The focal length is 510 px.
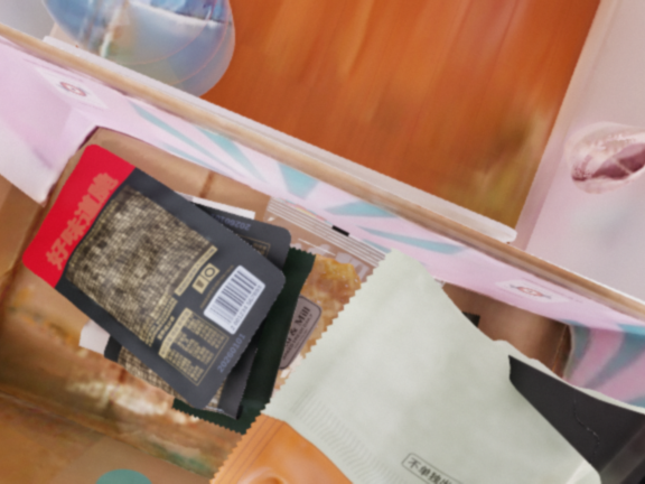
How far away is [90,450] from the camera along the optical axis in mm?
259

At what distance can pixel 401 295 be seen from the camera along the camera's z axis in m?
0.15

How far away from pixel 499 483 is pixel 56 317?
247 millimetres

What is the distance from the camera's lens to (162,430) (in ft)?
0.94

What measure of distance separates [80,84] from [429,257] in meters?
0.17

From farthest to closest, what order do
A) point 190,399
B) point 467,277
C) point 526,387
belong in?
point 467,277 → point 190,399 → point 526,387

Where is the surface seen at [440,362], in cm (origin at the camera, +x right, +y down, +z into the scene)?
(3.4, 3.5, 14.9)

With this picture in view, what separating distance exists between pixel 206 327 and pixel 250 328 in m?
0.02

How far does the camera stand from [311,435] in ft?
0.55

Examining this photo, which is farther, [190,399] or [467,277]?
[467,277]

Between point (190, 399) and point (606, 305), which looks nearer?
point (606, 305)

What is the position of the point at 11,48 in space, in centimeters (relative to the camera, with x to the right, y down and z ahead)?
(-12.4, -7.7, 20.1)

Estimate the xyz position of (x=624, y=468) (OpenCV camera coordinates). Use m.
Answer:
(0.054, 0.041, 0.094)

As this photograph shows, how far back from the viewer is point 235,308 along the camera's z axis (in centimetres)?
23.7

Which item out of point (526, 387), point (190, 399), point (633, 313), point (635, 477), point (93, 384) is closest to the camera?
point (635, 477)

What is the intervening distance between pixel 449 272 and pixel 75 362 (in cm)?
21.4

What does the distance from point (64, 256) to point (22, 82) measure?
0.287 ft

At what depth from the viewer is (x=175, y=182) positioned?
0.30 meters

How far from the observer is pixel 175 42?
2.629 ft

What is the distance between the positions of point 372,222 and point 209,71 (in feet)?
2.75

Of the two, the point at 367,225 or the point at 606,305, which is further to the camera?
the point at 367,225

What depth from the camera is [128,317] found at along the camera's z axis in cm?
24.7

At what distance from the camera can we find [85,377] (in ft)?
0.94
